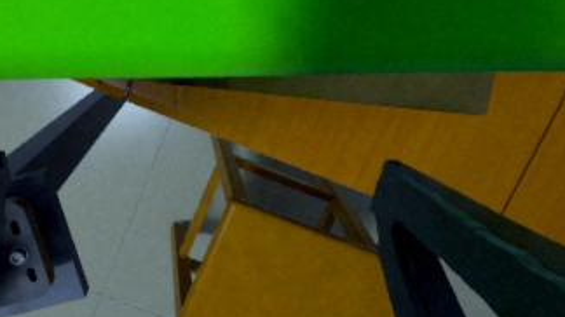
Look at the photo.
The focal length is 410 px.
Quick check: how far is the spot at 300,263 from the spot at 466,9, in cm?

65.0 cm.

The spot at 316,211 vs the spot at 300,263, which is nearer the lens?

The spot at 300,263.

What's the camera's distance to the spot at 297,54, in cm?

8.3 cm.

